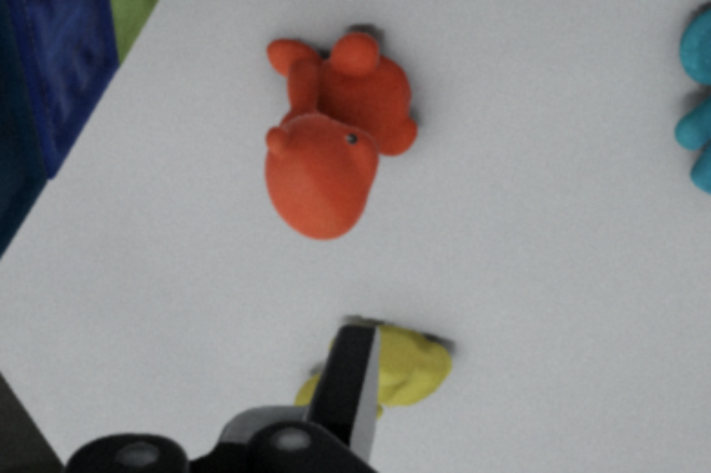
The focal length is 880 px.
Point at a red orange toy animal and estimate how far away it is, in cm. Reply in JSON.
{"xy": [327, 145], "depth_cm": 31.8}
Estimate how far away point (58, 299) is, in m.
0.477
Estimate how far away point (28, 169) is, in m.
0.202
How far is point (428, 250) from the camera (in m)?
0.440
